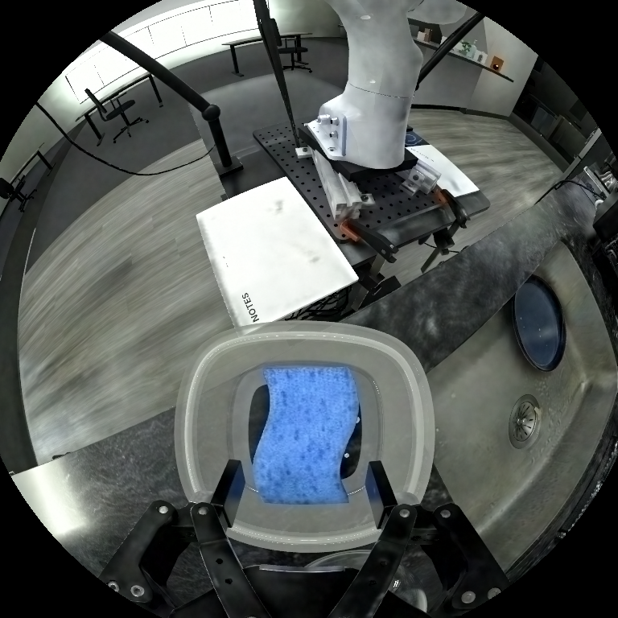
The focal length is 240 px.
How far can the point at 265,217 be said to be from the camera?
40.5 cm

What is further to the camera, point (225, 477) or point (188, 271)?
point (188, 271)

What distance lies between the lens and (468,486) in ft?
0.860

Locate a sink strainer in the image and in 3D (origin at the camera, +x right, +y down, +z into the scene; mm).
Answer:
(525, 424), at (442, 236, 295)

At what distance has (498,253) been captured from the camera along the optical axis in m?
0.244

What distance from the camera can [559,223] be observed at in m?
0.279

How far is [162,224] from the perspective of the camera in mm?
1366

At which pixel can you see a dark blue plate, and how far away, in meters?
(546, 324), 0.335 meters

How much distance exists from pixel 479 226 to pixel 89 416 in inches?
117.00

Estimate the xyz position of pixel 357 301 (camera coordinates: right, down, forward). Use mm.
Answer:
(111, -17, 531)

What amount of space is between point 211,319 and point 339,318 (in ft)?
2.093

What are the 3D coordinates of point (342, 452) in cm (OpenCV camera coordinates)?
(2.5, 10.9, 15.5)

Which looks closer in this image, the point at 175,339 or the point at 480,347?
the point at 480,347

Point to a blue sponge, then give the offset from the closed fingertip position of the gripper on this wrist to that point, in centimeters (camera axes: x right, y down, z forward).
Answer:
(319, 420), offset (1.1, -1.2, 4.2)

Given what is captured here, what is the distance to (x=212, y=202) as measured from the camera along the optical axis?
1.406 m

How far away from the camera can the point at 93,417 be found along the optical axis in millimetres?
924

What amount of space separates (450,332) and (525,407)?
0.375 m

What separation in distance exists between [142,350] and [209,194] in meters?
1.129

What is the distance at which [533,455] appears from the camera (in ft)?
0.851

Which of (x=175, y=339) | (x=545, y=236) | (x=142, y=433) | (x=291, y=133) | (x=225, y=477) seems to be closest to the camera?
(x=225, y=477)
